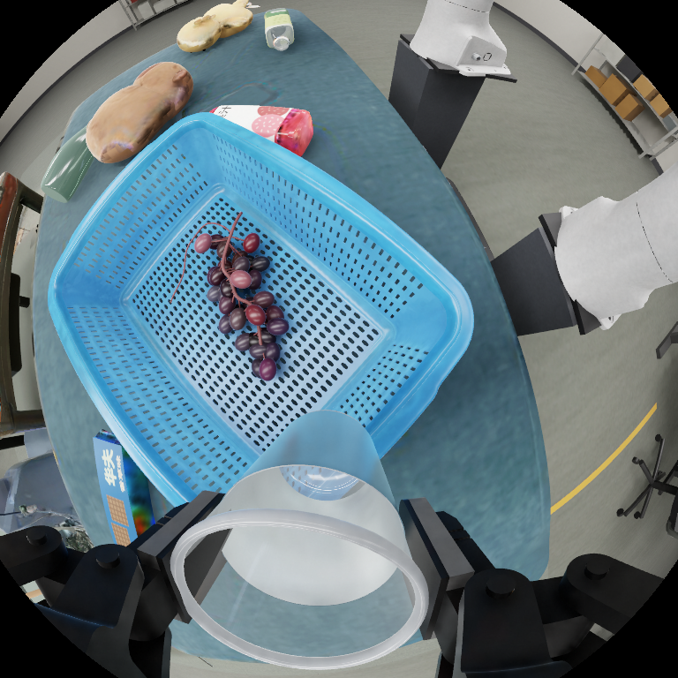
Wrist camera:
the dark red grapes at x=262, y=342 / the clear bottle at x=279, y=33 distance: 22 inches
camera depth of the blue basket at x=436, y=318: 8 inches
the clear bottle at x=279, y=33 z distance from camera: 11 inches
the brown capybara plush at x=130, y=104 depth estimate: 9 inches
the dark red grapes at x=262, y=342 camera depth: 10 inches
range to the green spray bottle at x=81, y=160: 10 inches
